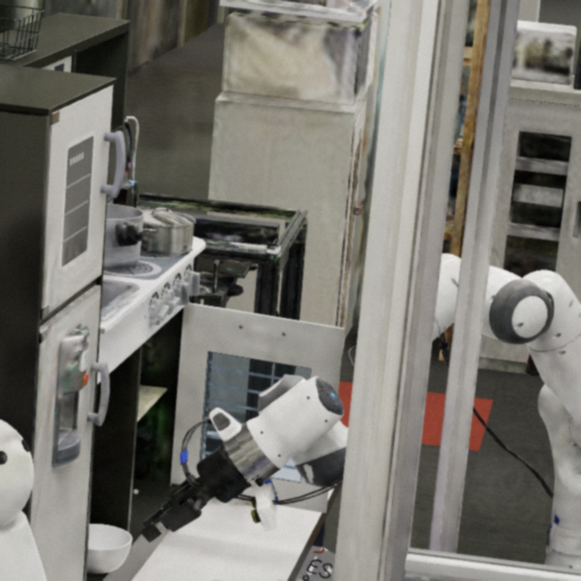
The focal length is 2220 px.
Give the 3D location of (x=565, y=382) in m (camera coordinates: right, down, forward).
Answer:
(0.452, 0.152, 3.651)

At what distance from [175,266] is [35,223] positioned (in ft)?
2.487

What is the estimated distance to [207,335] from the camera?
12.675ft

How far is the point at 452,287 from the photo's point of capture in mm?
3468

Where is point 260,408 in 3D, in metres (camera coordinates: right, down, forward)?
(-0.045, 0.180, 3.368)

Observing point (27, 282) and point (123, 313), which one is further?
point (123, 313)

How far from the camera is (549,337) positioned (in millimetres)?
3604

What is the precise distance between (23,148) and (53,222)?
0.118 m

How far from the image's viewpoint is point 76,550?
3315mm

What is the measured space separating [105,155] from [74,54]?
0.362 meters

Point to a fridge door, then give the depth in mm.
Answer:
(58,415), 3114 mm

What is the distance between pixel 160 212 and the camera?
3795 mm

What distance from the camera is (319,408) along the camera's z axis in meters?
3.292

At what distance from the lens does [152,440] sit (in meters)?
3.945

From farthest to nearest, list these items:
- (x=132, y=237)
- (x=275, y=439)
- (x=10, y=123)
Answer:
(x=132, y=237) → (x=275, y=439) → (x=10, y=123)

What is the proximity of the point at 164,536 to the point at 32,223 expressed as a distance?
1111 millimetres

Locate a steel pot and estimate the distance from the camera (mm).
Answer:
[153,235], 3734 mm

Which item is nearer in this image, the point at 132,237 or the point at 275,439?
the point at 275,439

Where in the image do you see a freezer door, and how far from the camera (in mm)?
(87, 166), 3110 mm

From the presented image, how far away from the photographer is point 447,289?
346.4 centimetres
